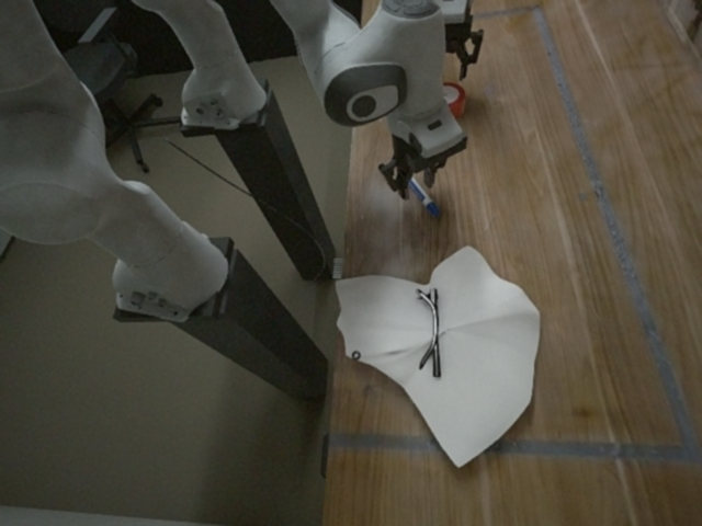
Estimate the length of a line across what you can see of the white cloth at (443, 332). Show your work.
Actual size ~ 29.4 cm
Endpoints: (387, 276), (523, 411)
Size in pixels = sqrt((523 - 387)**2 + (411 - 276)**2) = 192 px
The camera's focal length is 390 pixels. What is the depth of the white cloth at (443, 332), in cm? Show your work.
Depth = focal length * actual size / size in pixels = 390 * 29.4 / 192 = 59.7 cm
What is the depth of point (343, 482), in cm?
55.4
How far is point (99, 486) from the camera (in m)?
1.449
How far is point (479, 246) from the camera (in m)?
0.702
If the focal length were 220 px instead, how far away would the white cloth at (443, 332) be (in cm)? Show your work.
Depth = focal length * actual size / size in pixels = 220 * 29.4 / 192 = 33.7 cm
